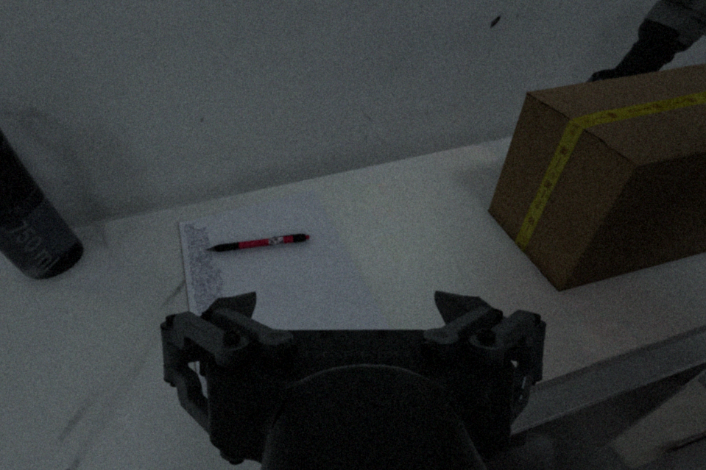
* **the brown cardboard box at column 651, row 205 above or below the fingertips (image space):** above
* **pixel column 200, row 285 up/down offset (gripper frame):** 0.07 m down
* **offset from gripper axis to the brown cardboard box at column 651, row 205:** 0.31 m right, 0.04 m up
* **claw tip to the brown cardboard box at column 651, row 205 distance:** 0.35 m
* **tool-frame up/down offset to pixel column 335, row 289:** 0.07 m down
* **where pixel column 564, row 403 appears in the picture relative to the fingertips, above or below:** below
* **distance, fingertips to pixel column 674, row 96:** 0.45 m
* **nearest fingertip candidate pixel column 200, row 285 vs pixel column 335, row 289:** pixel column 335, row 289
